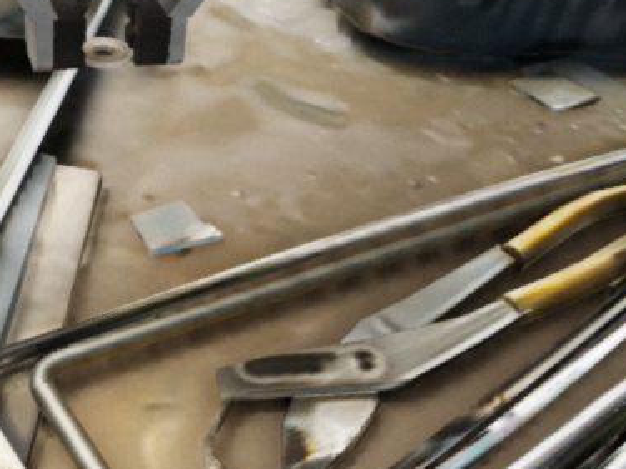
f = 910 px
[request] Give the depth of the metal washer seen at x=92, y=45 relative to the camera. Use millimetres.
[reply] 282 mm
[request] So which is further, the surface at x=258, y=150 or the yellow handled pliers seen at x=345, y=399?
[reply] The surface at x=258, y=150
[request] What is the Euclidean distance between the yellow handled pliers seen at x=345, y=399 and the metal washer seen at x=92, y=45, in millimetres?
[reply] 134 mm
